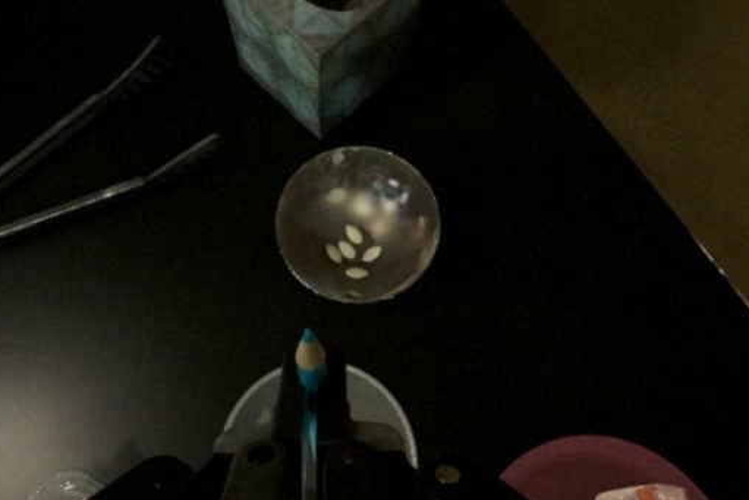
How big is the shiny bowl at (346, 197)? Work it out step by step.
True size ≈ 12.5 cm
Edge pixels: (275, 225), (439, 225)
Size in the image = 439 − 275 = 164 px
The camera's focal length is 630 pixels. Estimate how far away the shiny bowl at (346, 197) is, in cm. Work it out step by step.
Depth = focal length × true size / size in the image = 630 × 12.5 / 164 = 48.0 cm
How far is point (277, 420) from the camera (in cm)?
14.1
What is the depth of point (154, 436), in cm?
47.4
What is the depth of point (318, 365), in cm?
14.2
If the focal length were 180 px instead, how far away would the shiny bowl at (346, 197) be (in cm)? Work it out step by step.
Depth = focal length × true size / size in the image = 180 × 12.5 / 164 = 13.7 cm
